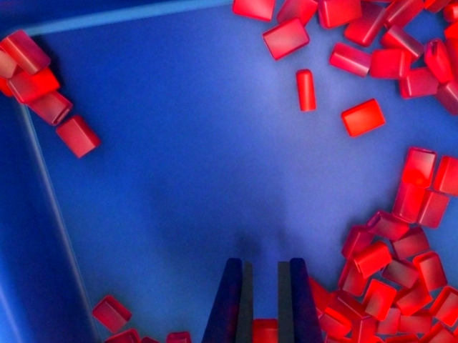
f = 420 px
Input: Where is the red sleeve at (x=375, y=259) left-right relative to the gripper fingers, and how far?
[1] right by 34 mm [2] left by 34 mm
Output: 1
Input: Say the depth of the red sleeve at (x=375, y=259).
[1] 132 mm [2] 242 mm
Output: 1
